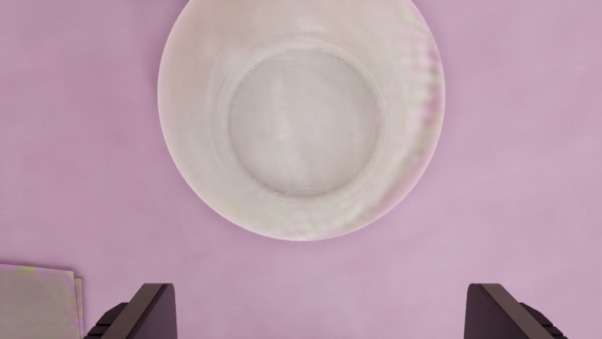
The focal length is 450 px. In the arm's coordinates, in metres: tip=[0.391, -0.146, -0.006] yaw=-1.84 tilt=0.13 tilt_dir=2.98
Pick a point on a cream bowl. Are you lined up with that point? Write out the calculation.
Cream bowl: at (250, 77)
Spot straight below the gripper: (313, 234)
Gap right in the image ≈ -0.020 m
Gap up in the image ≈ 0.058 m
Image right, in the arm's axes = (cos(yaw), sin(yaw)) = (cos(-1.84), sin(-1.84)) = (-0.266, -0.964)
Image up, in the arm's axes = (-sin(yaw), cos(yaw)) = (0.964, -0.266)
Move = gap right * image right + gap up * image up = -0.020 * (-0.266, -0.964) + 0.058 * (0.964, -0.266) = (0.061, 0.004) m
Goal = tip + move = (0.391, -0.146) + (0.061, 0.004) = (0.452, -0.142) m
Length of the move = sqrt(0.061^2 + 0.004^2) = 0.061 m
Lined up (within 0.02 m)? 0.061 >= 0.02, so no
